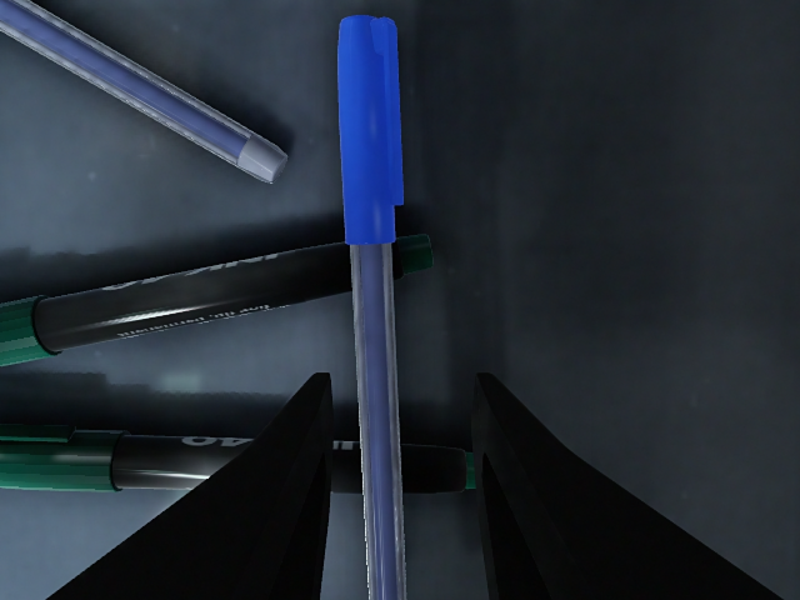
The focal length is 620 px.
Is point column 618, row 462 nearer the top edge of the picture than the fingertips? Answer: no
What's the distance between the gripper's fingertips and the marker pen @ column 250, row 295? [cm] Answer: 4.2 centimetres
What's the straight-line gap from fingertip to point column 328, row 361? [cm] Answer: 3.8 centimetres
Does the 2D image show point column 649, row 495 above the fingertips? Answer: no
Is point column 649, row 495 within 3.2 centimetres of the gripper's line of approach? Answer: no
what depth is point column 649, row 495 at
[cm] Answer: 15.8 centimetres
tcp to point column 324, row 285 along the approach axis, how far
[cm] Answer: 2.8 centimetres
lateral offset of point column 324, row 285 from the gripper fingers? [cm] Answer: left 1.7 centimetres
